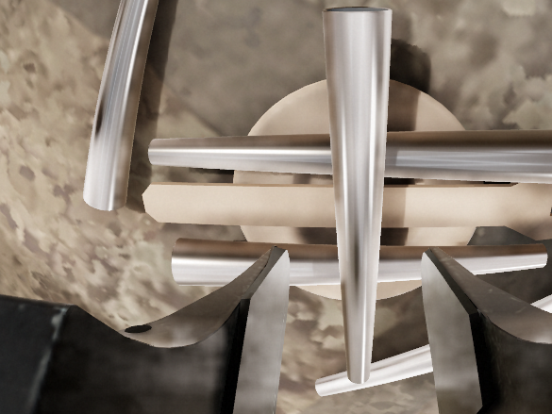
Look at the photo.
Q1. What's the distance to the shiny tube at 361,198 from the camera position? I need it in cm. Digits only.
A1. 14.3

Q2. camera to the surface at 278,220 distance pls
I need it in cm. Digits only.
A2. 18.4

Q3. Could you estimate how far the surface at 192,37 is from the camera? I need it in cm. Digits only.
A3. 16.9

